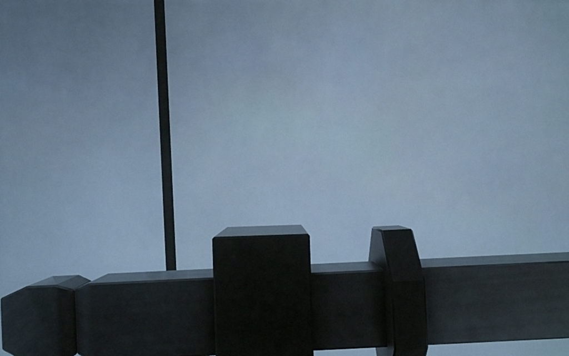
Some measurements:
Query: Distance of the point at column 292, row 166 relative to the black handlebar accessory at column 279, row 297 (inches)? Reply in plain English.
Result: Looks like 6.8 inches.
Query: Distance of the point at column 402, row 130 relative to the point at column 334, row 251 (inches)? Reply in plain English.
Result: Looks like 2.6 inches.
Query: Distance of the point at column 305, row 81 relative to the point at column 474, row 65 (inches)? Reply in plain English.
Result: Looks like 4.0 inches.
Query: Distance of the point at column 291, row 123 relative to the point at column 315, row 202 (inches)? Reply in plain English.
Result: Looks like 1.3 inches.
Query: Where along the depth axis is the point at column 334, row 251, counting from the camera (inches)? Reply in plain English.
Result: The camera is 10.8 inches from the point at column 334, row 251.
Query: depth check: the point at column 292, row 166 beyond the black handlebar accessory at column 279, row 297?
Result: Yep.
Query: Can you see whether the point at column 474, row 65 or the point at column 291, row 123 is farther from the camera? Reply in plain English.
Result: Probably the point at column 474, row 65.
